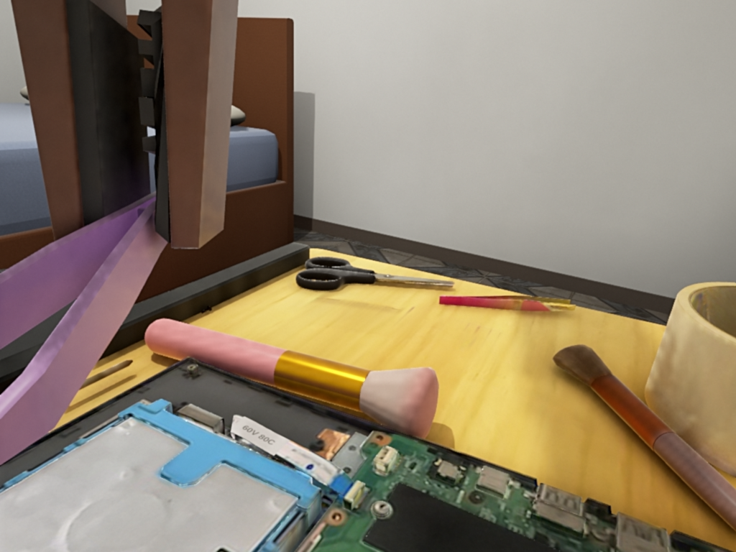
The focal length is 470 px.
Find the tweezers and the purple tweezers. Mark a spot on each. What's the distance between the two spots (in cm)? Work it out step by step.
Tweezers: at (511, 302), depth ≈ 29.6 cm
Purple tweezers: at (88, 269), depth ≈ 7.0 cm
Offset in the image plane ≈ 13.2 cm
Depth offset = 29.6 - 7.0 = 22.6 cm
Straight-line distance = √(offset in the image plane² + depth offset²) = √(13.2² + 22.6²) = 26.2 cm
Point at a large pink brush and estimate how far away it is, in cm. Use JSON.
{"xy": [417, 387], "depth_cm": 16.4}
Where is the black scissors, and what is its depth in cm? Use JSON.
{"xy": [334, 272], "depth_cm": 32.6}
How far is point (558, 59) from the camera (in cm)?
174.4
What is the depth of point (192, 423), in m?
0.157
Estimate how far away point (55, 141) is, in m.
0.071
